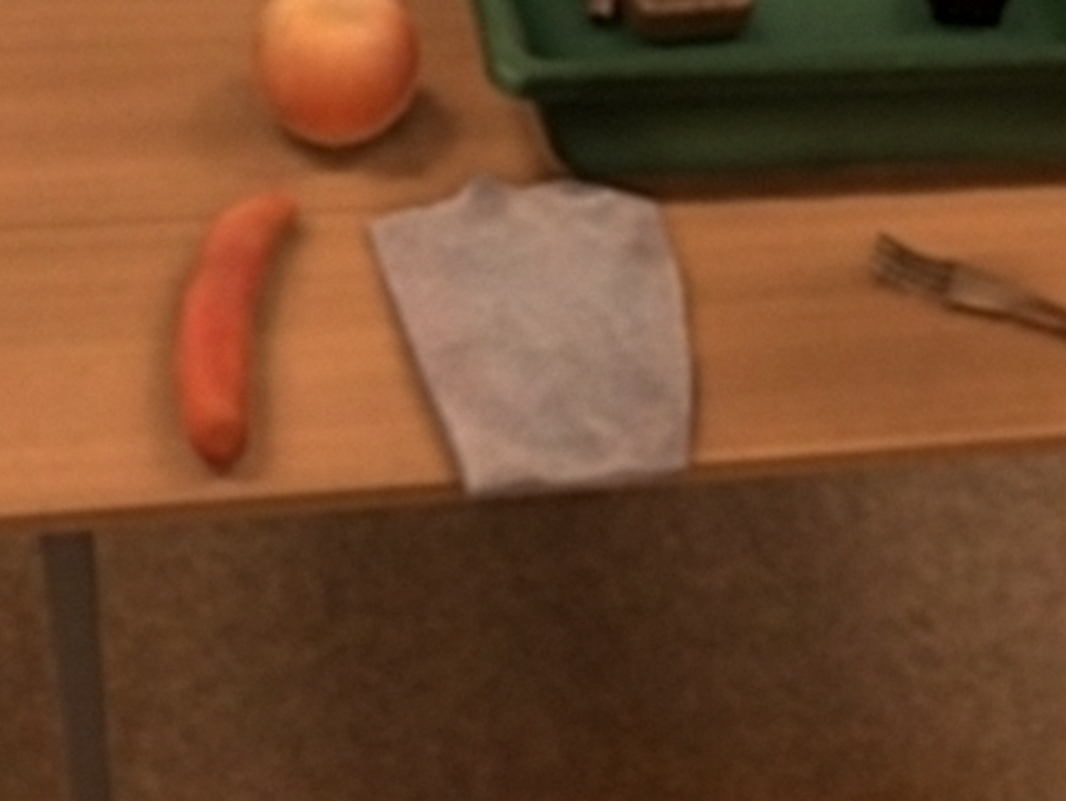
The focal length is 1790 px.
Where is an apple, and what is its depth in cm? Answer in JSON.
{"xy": [364, 62], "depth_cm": 71.3}
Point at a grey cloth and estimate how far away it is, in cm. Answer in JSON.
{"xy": [508, 368], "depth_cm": 67.7}
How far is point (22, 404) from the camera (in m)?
0.657
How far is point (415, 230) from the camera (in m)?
0.721
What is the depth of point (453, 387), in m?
0.666
